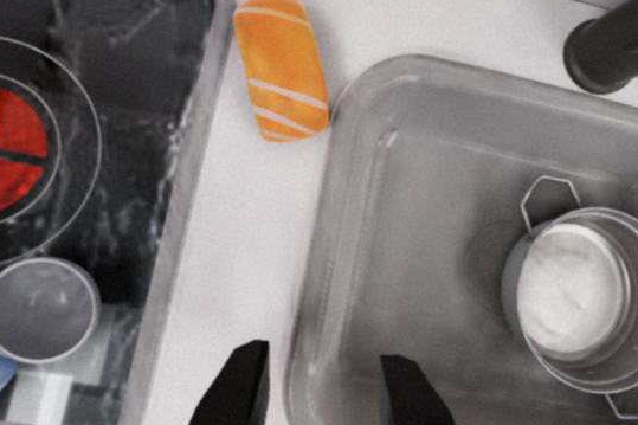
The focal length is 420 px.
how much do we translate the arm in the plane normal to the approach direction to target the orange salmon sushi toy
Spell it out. two centimetres left and twelve centimetres up
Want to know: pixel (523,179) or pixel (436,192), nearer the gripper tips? pixel (436,192)
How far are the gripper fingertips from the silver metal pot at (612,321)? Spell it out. twenty-one centimetres
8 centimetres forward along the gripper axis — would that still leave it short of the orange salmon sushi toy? no
